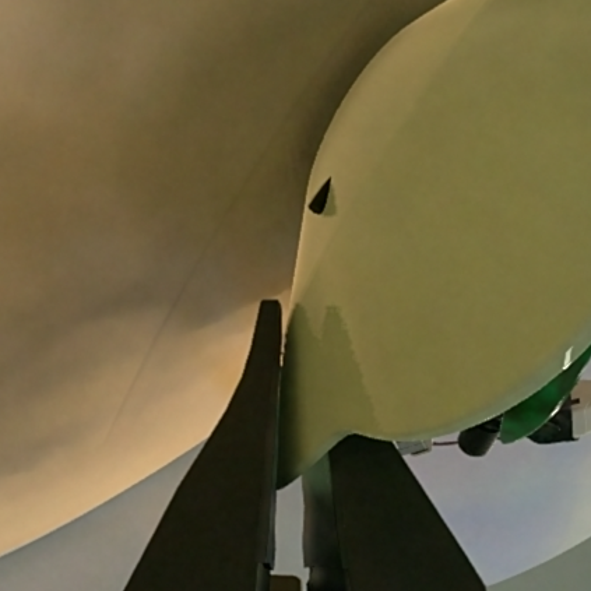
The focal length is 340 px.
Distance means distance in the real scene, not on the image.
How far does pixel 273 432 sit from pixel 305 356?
0.015 m

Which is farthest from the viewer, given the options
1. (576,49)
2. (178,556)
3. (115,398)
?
(115,398)

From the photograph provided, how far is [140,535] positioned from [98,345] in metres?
0.532

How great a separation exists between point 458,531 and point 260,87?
98.1 cm

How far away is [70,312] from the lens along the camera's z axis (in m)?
0.073

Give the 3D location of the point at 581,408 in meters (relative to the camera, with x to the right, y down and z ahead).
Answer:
(0.339, 0.146, 0.291)

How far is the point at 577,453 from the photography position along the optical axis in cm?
50.1

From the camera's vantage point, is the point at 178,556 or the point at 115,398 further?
the point at 115,398

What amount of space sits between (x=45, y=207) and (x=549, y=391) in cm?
14.1

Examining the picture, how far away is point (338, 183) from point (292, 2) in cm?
3.9

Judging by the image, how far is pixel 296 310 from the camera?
2.87 inches

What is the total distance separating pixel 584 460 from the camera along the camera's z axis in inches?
19.41

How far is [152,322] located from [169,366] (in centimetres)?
5.3

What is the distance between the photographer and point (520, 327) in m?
0.019

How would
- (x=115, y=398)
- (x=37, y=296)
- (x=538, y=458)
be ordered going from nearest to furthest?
(x=37, y=296), (x=115, y=398), (x=538, y=458)

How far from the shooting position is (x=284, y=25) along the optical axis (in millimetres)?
53

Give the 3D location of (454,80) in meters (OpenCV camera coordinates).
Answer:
(0.021, -0.026, 0.034)

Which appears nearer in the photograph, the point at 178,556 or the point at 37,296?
the point at 178,556

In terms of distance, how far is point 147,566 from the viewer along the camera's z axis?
37 millimetres

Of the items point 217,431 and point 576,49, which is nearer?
point 576,49

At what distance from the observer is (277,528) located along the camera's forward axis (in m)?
0.569

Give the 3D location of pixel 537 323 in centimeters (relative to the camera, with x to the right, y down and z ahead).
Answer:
(1.5, 0.2, 1.8)

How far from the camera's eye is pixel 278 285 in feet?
0.599
